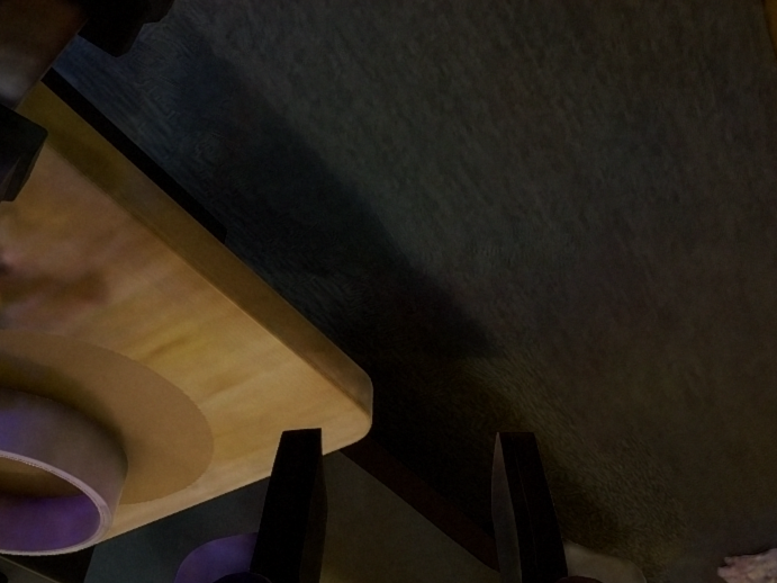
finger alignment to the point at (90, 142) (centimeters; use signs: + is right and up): (-8.8, 4.8)
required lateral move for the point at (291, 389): left
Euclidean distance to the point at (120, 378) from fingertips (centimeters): 15.2
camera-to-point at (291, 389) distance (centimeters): 25.9
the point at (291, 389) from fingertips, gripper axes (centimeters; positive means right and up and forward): (-4.2, -4.7, 10.8)
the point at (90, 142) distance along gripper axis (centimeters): 8.4
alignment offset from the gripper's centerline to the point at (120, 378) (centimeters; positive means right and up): (-10.2, -4.0)
